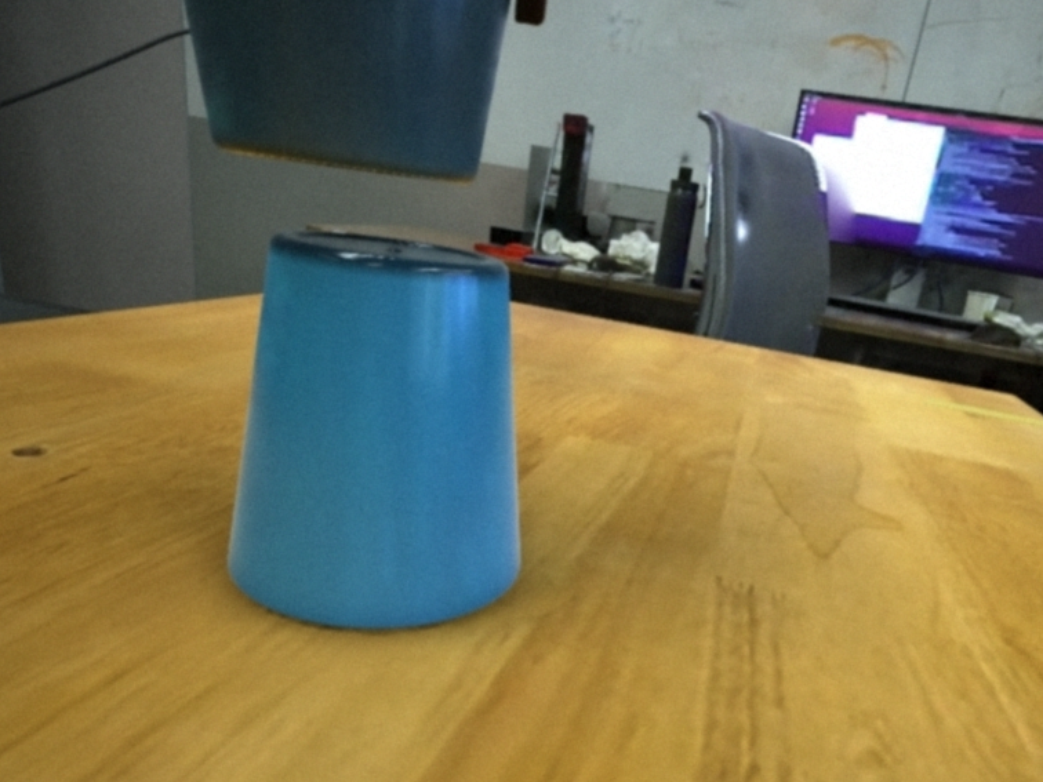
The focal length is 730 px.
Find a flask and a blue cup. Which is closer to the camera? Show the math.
Flask: pixel (678, 199), depth ≈ 166.6 cm
Blue cup: pixel (392, 539), depth ≈ 16.9 cm
Depths: 16.9 < 166.6
Answer: blue cup
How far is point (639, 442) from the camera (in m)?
0.35
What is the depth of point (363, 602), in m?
0.17
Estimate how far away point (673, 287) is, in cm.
173.5
